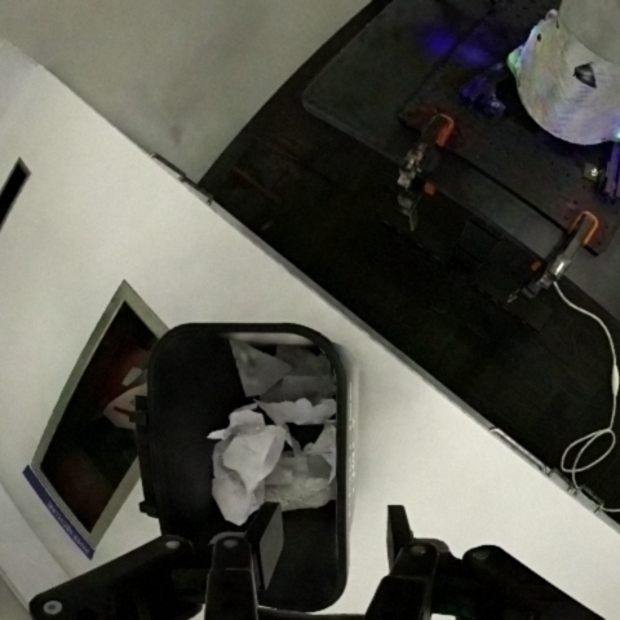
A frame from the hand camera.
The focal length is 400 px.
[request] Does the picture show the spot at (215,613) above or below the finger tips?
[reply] below
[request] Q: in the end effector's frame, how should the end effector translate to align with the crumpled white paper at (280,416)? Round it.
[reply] 5 cm left; 1 cm up
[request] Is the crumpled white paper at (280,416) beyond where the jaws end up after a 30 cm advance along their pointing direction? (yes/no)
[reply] no
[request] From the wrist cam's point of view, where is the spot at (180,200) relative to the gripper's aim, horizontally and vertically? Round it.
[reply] 20 cm left; 23 cm up
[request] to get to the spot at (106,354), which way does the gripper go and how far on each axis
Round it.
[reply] 32 cm left; 5 cm up; 29 cm forward
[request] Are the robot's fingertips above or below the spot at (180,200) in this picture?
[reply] below
